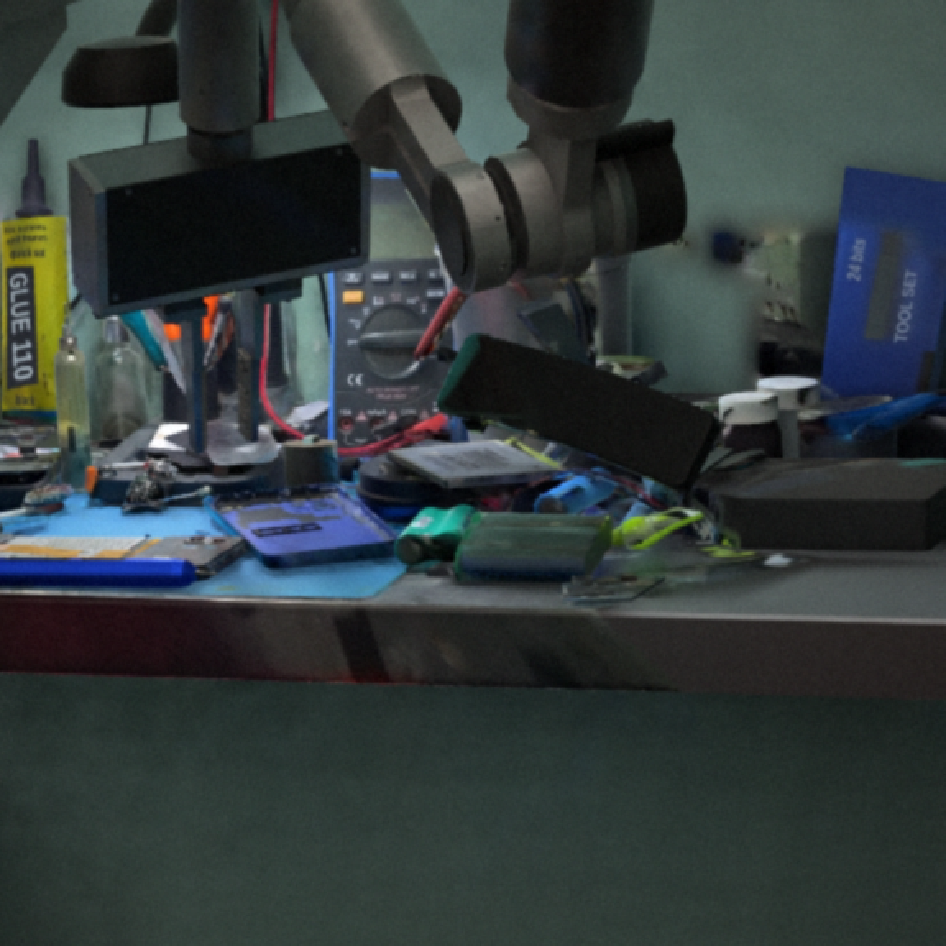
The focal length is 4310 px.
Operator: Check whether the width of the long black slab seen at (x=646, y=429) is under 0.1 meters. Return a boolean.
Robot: True
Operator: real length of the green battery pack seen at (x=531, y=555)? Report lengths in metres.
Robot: 0.08 meters.
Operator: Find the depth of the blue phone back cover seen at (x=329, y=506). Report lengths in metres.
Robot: 2.52 meters.
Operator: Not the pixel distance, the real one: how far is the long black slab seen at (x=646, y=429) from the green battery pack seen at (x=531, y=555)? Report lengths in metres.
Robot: 0.10 meters.
